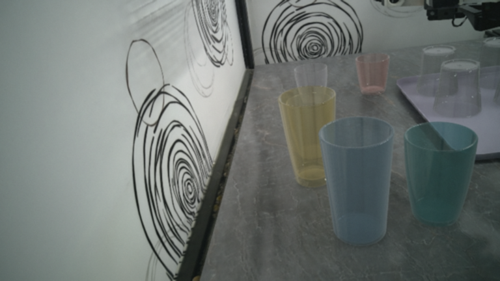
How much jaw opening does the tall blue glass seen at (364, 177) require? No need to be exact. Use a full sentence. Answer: The span of the tall blue glass seen at (364, 177) from edge to edge is 3 inches.
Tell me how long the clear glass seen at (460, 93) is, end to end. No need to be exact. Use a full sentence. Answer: Measured along its longest side, the clear glass seen at (460, 93) is about 4 inches.
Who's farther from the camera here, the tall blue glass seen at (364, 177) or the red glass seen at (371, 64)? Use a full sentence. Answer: Between the tall blue glass seen at (364, 177) and the red glass seen at (371, 64), the one lying at greater depth is the red glass.
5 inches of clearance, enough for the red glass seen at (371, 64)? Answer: Yes.
